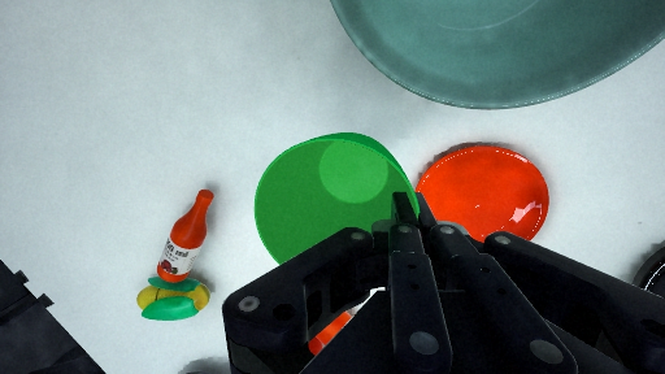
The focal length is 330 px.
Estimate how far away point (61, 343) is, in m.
1.47
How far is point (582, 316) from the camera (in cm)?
10.8
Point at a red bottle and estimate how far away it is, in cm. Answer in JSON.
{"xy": [183, 231], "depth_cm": 30.7}
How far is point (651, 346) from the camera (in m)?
0.08
